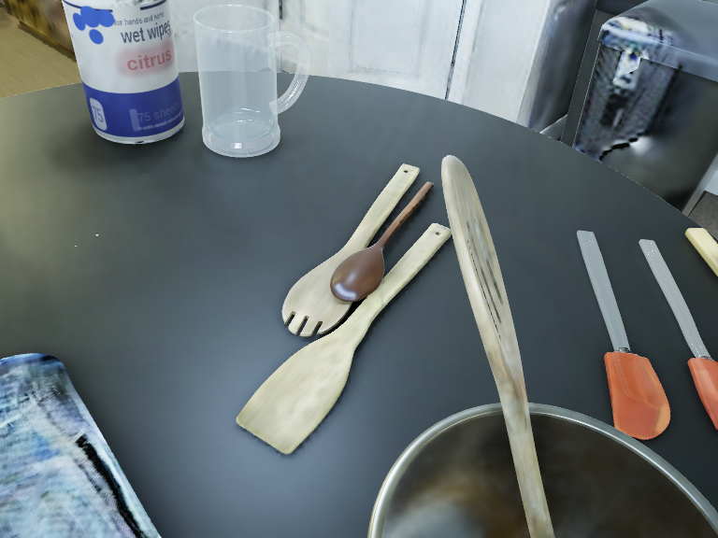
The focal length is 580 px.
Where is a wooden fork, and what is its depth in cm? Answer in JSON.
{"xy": [322, 300], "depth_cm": 51.4}
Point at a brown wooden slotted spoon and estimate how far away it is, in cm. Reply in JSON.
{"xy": [480, 244], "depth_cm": 23.1}
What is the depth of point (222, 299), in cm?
51.1
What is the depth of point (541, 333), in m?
0.510
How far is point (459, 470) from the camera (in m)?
0.279
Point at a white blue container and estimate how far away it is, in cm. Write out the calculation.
Location: (138, 68)
Edges: (80, 74), (177, 62)
Apparent span = √((177 - 80)² + (74 - 62)²) = 98 px
Real span ≈ 10.7 cm
Distance = focal length × real span / apparent span = 580 × 10.7 / 98 = 63.3 cm
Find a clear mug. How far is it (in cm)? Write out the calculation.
Location: (242, 106)
Edges: (249, 5), (260, 154)
Apparent span = √((260 - 249)² + (154 - 5)²) = 149 px
Real span ≈ 16.7 cm
Distance = focal length × real span / apparent span = 580 × 16.7 / 149 = 65.0 cm
